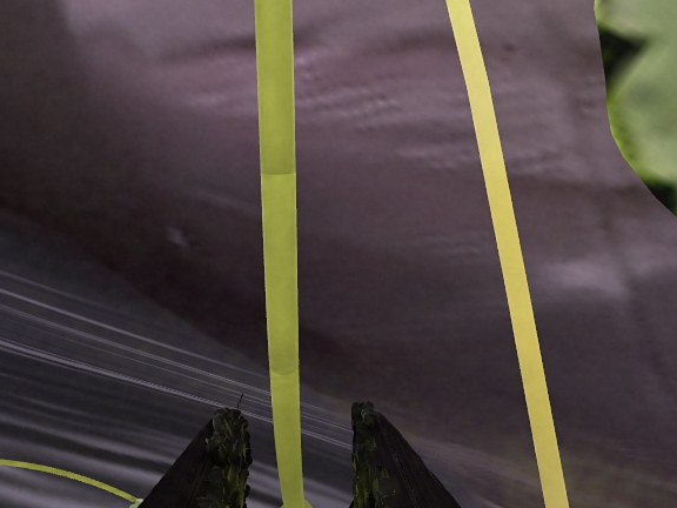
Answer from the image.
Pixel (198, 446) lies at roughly 8cm from the camera.
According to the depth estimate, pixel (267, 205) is 6cm from the camera.
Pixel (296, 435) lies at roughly 8cm from the camera.
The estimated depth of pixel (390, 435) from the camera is 8cm.
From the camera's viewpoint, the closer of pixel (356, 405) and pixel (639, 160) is pixel (639, 160).
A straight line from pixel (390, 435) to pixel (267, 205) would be 4cm long.
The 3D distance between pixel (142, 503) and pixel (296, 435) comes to 2cm.
